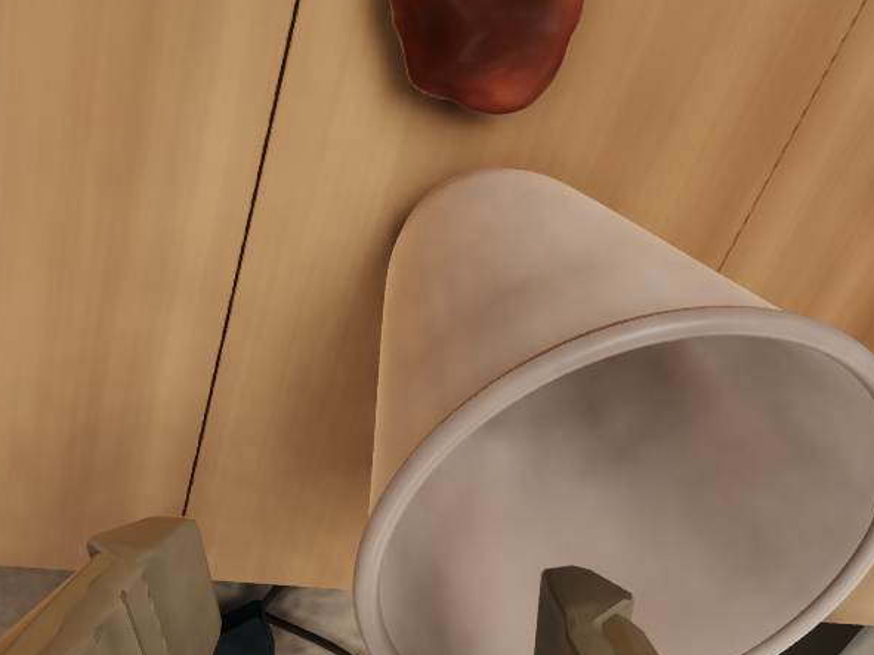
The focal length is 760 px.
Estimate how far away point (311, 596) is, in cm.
97.6
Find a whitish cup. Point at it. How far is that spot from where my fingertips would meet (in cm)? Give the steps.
Where the fingertips would meet: at (384, 586), depth ≈ 13.0 cm
Whitish cup: at (611, 422), depth ≈ 21.5 cm
Ahead = object depth - fingertip depth = 21.5 - 13.0 = 8.5 cm
Right of the fingertips ≈ 5.6 cm
Down from the fingertips ≈ -1.6 cm
Total distance = √(ahead² + right² + down²) = √(8.5² + 5.6² + (-1.6)²) = 10.3 cm
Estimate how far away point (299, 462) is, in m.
0.268
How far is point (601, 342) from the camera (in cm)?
10.9
